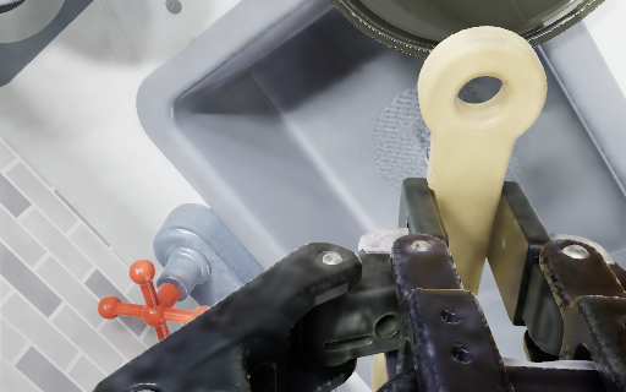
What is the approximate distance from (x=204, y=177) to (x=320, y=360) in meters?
0.187

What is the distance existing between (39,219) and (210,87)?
4.47 inches

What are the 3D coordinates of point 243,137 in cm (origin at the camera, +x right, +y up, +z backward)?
(-3.6, 3.0, -31.9)

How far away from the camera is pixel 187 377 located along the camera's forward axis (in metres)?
0.088

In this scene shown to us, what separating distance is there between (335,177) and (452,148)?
214 millimetres

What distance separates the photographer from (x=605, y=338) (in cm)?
9.1

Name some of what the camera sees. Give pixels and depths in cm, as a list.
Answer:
- red cross tap handle [169, 297]: 28.3 cm
- wooden spoon [466, 153]: 14.8 cm

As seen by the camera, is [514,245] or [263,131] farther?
[263,131]

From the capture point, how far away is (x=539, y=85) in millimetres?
136

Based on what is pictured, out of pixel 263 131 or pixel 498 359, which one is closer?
pixel 498 359

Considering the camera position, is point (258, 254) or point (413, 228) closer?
point (413, 228)

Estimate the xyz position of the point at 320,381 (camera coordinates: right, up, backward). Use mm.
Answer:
(2, -37, -121)

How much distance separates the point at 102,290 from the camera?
0.330 m

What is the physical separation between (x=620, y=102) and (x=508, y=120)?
109 mm

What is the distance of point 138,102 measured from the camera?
0.284 meters

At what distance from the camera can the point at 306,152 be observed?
0.353m

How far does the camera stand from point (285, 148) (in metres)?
0.340

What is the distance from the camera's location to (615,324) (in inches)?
3.70
